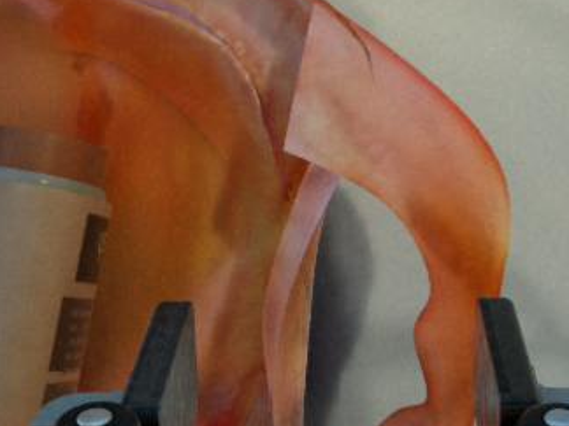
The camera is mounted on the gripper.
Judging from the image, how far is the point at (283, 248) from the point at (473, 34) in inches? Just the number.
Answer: 3.8
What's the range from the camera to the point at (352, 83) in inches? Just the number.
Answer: 10.1
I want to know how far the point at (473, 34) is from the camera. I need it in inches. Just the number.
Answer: 12.6
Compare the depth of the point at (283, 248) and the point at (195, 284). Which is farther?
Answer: point at (195, 284)
